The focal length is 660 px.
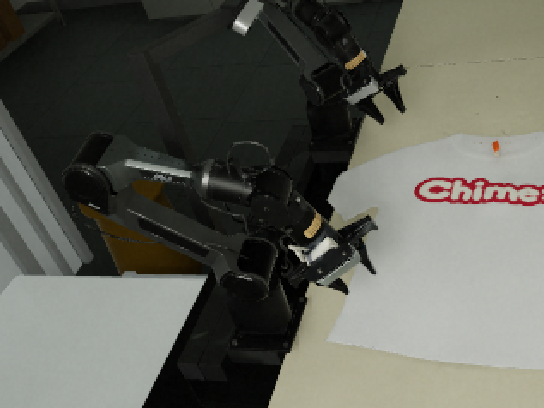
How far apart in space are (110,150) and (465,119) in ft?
2.956

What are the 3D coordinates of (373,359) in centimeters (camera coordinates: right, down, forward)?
(16.6, 25.4, 104.9)

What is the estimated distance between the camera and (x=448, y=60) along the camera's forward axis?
178.5 centimetres

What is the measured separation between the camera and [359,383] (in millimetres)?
1019

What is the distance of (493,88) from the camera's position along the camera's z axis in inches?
63.74

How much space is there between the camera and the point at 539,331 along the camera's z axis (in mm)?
998

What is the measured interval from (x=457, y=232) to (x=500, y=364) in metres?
0.326

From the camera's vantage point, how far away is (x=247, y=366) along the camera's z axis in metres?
1.233

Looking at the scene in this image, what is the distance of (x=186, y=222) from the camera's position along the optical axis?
104.6 cm

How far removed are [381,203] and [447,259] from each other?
0.229m

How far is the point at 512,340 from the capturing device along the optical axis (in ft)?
3.281

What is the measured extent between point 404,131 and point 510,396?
78.9 centimetres

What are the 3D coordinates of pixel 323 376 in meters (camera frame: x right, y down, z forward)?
(0.084, 0.280, 1.050)

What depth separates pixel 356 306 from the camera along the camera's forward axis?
3.775ft

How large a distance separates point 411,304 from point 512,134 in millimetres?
554

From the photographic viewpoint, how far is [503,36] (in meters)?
1.820

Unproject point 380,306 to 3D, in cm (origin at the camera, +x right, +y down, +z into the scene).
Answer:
(19.1, 18.0, 113.5)
